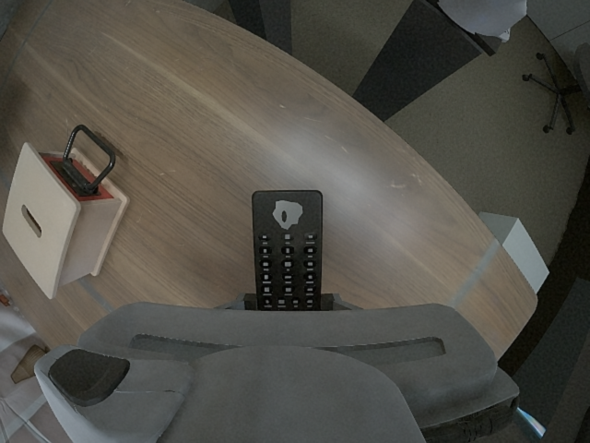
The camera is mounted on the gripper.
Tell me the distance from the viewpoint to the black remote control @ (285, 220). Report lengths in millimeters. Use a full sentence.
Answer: The estimated depth of the black remote control @ (285, 220) from the camera is 167mm.
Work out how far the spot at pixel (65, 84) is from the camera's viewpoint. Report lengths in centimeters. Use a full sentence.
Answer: The z-distance from the camera to the spot at pixel (65, 84) is 28.9cm.
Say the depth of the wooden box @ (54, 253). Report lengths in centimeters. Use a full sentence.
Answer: The wooden box @ (54, 253) lies at roughly 21.2cm from the camera.
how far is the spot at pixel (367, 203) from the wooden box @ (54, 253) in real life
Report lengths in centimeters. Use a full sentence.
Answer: The segment joining the wooden box @ (54, 253) and the spot at pixel (367, 203) has a length of 38.8cm.
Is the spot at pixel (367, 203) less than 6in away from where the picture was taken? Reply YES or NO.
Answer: NO.
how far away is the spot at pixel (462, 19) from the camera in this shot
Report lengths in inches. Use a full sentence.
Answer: From the viewpoint of this photo, the spot at pixel (462, 19) is 10.0in away.
